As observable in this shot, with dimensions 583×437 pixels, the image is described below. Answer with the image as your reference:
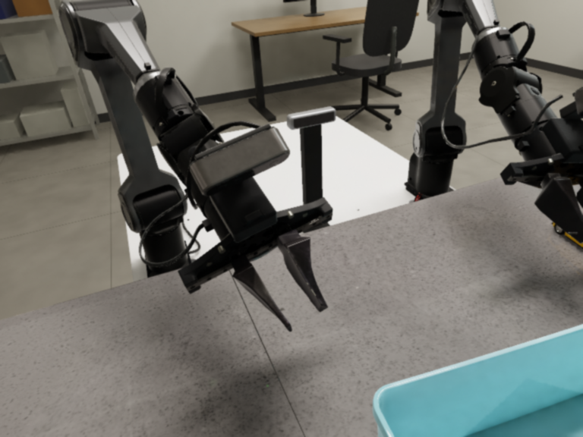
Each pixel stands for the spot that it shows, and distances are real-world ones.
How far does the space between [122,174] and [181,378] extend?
817 millimetres

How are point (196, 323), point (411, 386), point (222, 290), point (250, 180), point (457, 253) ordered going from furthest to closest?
1. point (457, 253)
2. point (222, 290)
3. point (196, 323)
4. point (250, 180)
5. point (411, 386)

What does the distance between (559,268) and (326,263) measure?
1.049ft

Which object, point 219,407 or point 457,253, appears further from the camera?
point 457,253

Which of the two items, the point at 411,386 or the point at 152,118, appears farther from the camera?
the point at 152,118

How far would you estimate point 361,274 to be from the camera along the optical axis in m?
0.573

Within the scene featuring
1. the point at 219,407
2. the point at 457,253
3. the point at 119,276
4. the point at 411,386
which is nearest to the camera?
the point at 411,386

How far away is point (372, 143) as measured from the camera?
1.209 metres

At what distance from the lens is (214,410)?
41.3cm

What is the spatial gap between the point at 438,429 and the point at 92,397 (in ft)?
1.143

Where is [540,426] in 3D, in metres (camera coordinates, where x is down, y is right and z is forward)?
(0.194, 0.231, 0.379)

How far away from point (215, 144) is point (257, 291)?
0.172m

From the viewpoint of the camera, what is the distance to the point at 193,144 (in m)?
0.429

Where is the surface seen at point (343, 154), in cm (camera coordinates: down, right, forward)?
(-18.2, 14.8, 115.7)

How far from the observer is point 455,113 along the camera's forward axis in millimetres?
822

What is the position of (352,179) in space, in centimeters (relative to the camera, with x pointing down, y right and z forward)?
(-9.9, 15.4, 102.8)

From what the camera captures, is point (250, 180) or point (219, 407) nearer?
point (250, 180)

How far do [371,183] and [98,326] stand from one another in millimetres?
697

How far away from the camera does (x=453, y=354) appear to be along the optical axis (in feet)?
1.486

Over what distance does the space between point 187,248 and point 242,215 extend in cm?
7.0

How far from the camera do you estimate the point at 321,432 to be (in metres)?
0.388

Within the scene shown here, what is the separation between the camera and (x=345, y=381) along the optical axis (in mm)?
432

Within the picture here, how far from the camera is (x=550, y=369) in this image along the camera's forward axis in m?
0.362
